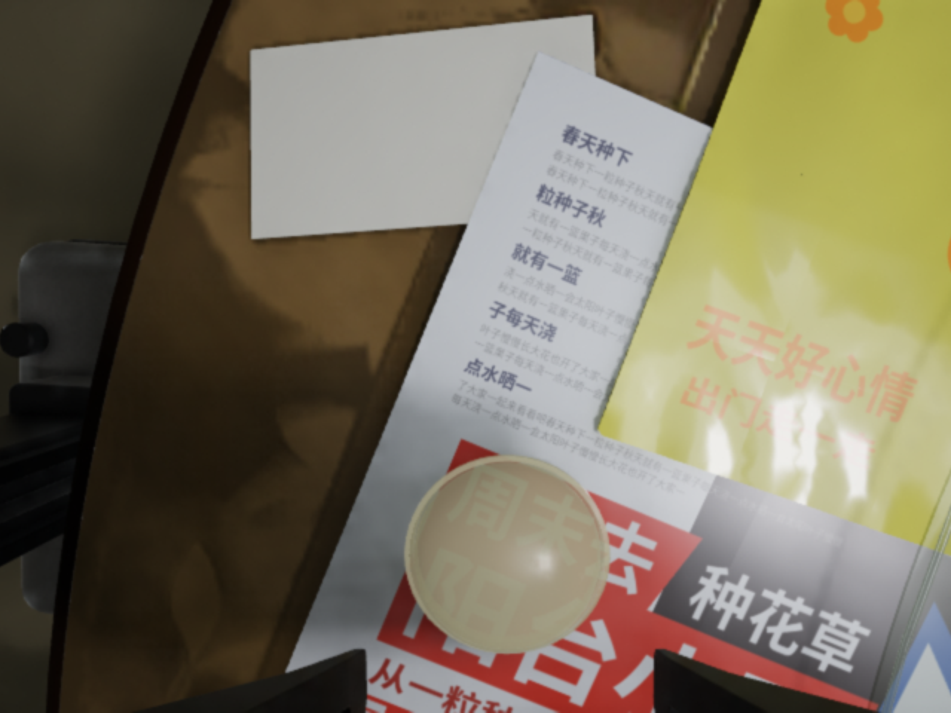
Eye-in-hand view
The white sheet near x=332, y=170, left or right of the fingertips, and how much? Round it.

5 centimeters left

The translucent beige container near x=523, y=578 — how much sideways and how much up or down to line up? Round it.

0 centimeters right / 2 centimeters up

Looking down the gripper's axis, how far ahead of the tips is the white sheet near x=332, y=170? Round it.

3 centimeters

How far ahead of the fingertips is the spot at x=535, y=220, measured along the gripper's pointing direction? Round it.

3 centimeters

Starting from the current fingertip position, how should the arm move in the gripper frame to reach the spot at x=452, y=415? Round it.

2 centimeters left / 6 centimeters up / 3 centimeters forward

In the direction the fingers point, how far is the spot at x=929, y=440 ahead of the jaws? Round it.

3 centimeters

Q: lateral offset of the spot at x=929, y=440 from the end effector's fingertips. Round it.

12 centimeters right

